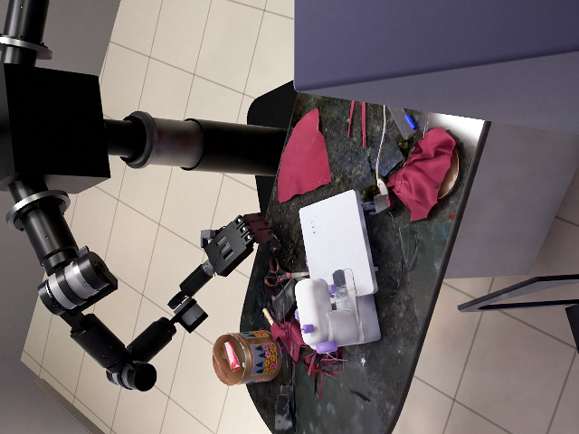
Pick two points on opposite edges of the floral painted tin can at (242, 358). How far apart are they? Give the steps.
Real span ~ 20.0 cm
Edge pixels: (211, 361), (282, 355)
Apparent span = sqrt((282 - 211)**2 + (361 - 355)**2) = 71 px
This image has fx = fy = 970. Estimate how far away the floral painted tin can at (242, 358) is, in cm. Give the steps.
Distance from the camera = focal length * real span / apparent span = 970 * 20.0 / 71 = 273.2 cm
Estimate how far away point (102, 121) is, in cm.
259.2
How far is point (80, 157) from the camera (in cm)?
251.6
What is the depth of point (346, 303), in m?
2.468
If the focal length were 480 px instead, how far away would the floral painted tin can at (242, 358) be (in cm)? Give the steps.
Distance from the camera = focal length * real span / apparent span = 480 * 20.0 / 71 = 135.2 cm
